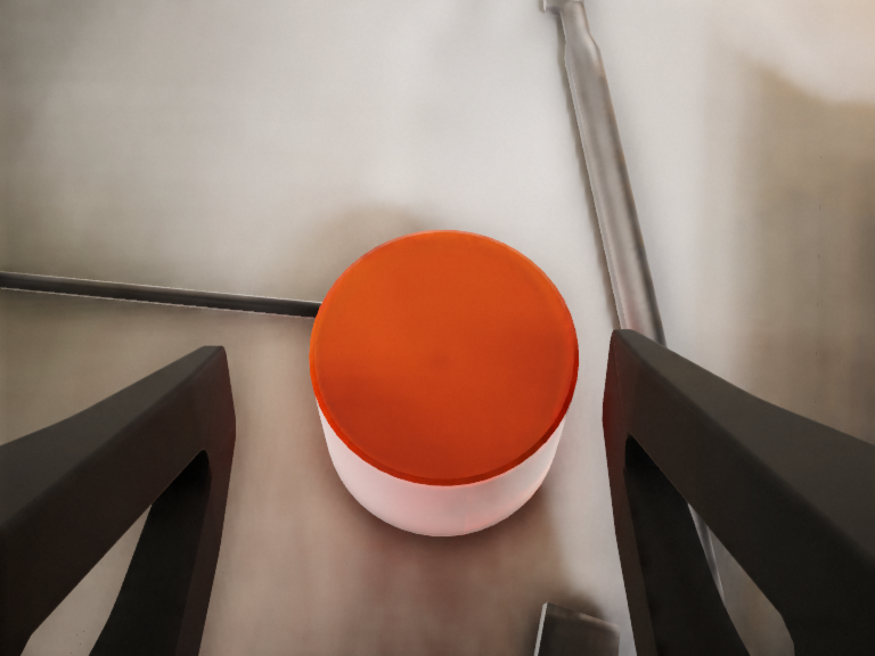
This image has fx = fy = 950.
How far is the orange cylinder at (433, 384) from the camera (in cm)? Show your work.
Real span ≈ 3.2 cm
Opposite edges: (319, 413), (578, 348)
Span in the image = sqrt((578 - 319)^2 + (413 - 348)^2) = 267 px
Distance from the camera = focal length * real span / span in the image = 950 * 3.2 / 267 = 11.4 cm
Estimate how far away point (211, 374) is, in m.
0.115
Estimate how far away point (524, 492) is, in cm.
13.3
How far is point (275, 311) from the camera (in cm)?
15.1
